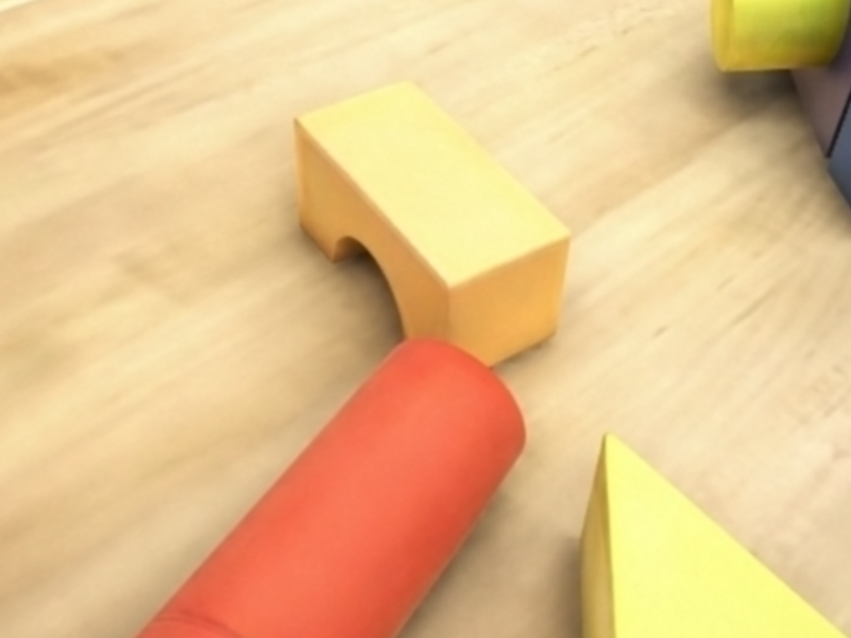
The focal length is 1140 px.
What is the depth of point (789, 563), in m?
0.27
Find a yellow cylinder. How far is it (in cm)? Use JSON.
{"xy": [793, 32], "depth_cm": 37.6}
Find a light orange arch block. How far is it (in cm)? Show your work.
Pixel: (478, 240)
Edges: (306, 113), (544, 340)
Apparent span = sqrt((544 - 306)**2 + (340 - 113)**2) = 329 px
Actual span ~ 8.8 cm
Depth = focal length * actual span / apparent span = 1140 * 8.8 / 329 = 30.5 cm
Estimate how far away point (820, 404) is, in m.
0.30
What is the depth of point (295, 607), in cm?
20.5
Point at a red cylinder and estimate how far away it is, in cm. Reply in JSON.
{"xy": [238, 632], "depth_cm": 19.9}
